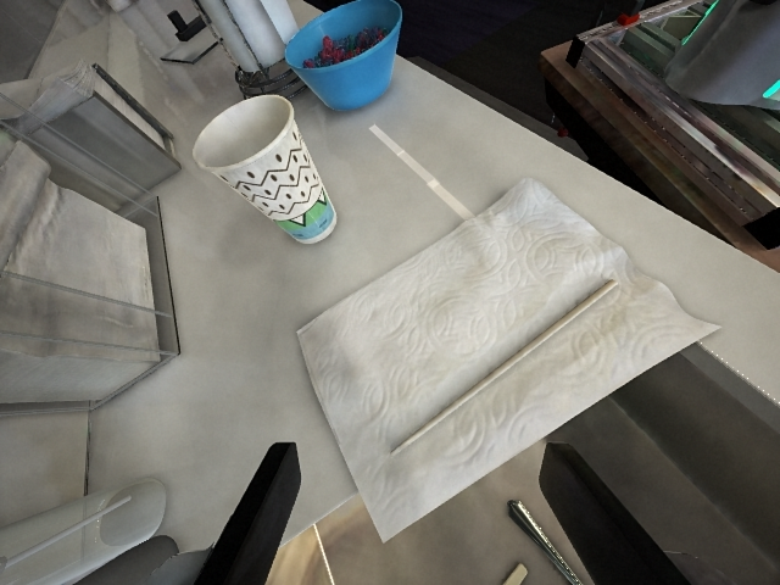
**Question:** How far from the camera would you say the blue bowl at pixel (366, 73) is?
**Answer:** Looks like 0.308 m.

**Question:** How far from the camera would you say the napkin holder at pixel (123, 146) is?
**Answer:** Looks like 0.344 m.

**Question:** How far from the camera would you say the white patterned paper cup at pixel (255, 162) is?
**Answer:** Looks like 0.167 m.

